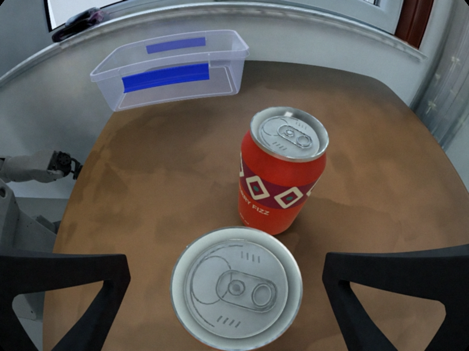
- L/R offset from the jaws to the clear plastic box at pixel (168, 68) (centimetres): 10.5 to the left
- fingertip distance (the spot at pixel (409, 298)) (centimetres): 25.6
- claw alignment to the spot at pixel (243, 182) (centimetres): 1.2 to the right / 3.1 up
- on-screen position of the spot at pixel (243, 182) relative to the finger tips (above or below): above
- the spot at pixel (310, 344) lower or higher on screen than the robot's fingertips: lower
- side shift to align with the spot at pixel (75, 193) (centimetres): 23.2 to the left
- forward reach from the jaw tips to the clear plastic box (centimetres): 22.5
